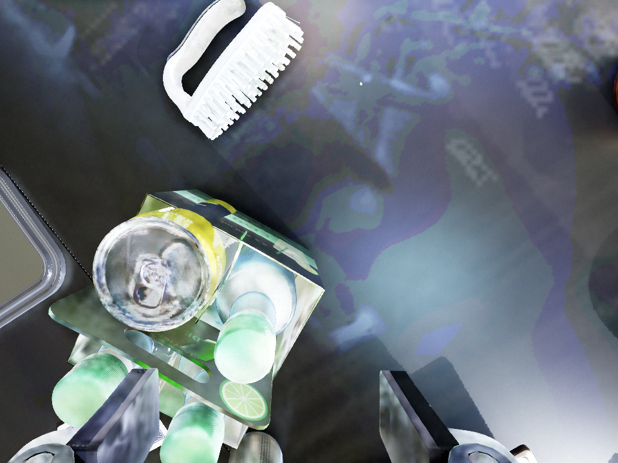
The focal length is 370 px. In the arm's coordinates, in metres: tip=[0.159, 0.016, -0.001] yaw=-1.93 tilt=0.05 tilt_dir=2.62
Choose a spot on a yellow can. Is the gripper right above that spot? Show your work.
Yellow can: pixel (167, 286)
Spot straight below the gripper: (272, 347)
Gap right in the picture: about -0.049 m
Gap up in the picture: about 0.020 m
Picture right, in the arm's axes = (cos(yaw), sin(yaw)) = (cos(-1.93), sin(-1.93)) = (-0.352, -0.936)
Picture up, in the arm's axes = (-sin(yaw), cos(yaw)) = (0.936, -0.352)
Move = gap right * picture right + gap up * picture up = -0.049 * (-0.352, -0.936) + 0.020 * (0.936, -0.352) = (0.036, 0.039) m
New position = tip + move = (0.159, 0.016) + (0.036, 0.039) = (0.195, 0.055) m
Distance to move = sqrt(0.036^2 + 0.039^2) = 0.053 m
Lined up (within 0.02 m)? 0.053 >= 0.02, so no
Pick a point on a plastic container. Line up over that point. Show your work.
Plastic container: pixel (8, 289)
Spot straight below the gripper: (272, 347)
Gap right in the picture: about -0.233 m
Gap up in the picture: about -0.025 m (as if seen from straight overhead; perspective puts the point's pixel above the landing spot)
Picture right, in the arm's axes = (cos(yaw), sin(yaw)) = (cos(-1.93), sin(-1.93)) = (-0.352, -0.936)
Picture up, in the arm's axes = (-sin(yaw), cos(yaw)) = (0.936, -0.352)
Move = gap right * picture right + gap up * picture up = -0.233 * (-0.352, -0.936) + (-0.025) * (0.936, -0.352) = (0.059, 0.227) m
New position = tip + move = (0.159, 0.016) + (0.059, 0.227) = (0.218, 0.243) m
Distance to move = sqrt(0.059^2 + 0.227^2) = 0.235 m
Lined up before the move (within 0.02 m)? 0.235 >= 0.02, so no
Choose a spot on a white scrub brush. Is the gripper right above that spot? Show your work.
White scrub brush: pixel (242, 73)
Spot straight below the gripper: (272, 347)
Gap right in the picture: about -0.024 m
Gap up in the picture: about 0.143 m
Picture right, in the arm's axes = (cos(yaw), sin(yaw)) = (cos(-1.93), sin(-1.93)) = (-0.352, -0.936)
Picture up, in the arm's axes = (-sin(yaw), cos(yaw)) = (0.936, -0.352)
Move = gap right * picture right + gap up * picture up = -0.024 * (-0.352, -0.936) + 0.143 * (0.936, -0.352) = (0.142, -0.028) m
New position = tip + move = (0.159, 0.016) + (0.142, -0.028) = (0.301, -0.012) m
Distance to move = sqrt(0.142^2 + (-0.028)^2) = 0.145 m
Lined up (within 0.02 m)? 0.145 >= 0.02, so no
